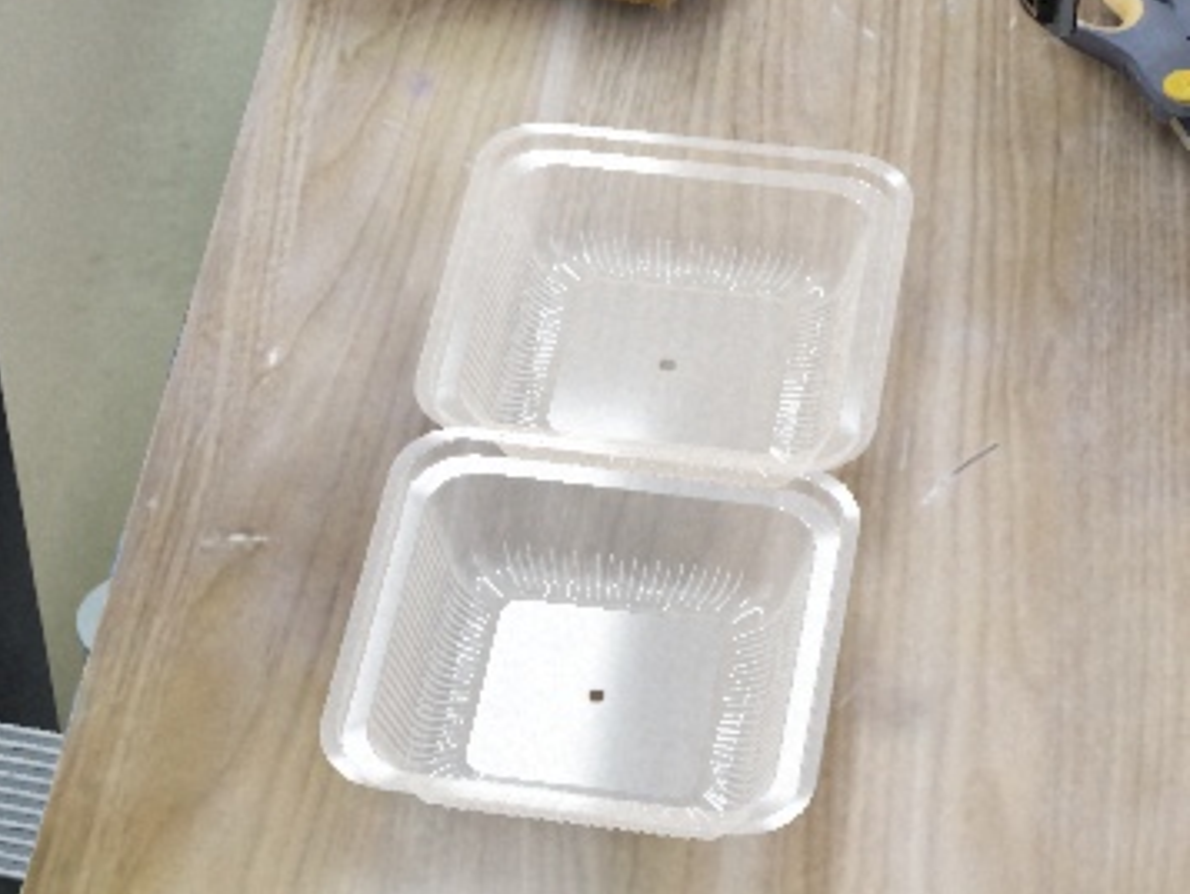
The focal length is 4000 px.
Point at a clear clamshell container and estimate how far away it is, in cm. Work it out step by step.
Position in the image: (561, 421)
Opposite edges: (413, 440), (859, 514)
Size in pixels = sqrt((859 - 413)^2 + (514 - 440)^2) = 452 px
True size ≈ 14.7 cm
Distance from the camera = focal length * true size / size in pixels = 4000 * 14.7 / 452 = 130.1 cm
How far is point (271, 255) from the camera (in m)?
1.429
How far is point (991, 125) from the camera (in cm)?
145.3
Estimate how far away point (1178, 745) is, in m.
1.255
